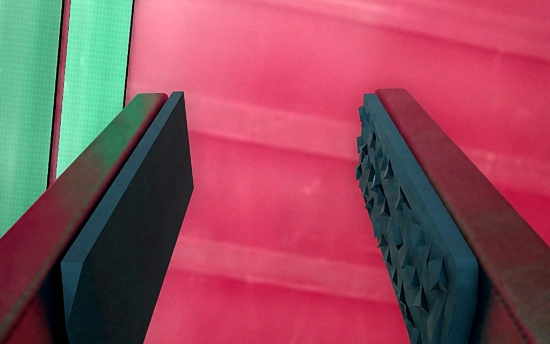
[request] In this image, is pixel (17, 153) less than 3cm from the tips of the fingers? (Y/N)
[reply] N.
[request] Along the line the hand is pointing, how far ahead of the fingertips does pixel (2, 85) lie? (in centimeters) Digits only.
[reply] 3.2
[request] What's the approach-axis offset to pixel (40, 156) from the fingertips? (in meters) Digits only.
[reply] 0.026
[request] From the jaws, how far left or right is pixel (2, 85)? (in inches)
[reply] 2.7 left
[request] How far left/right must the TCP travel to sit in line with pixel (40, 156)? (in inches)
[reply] 2.3 left
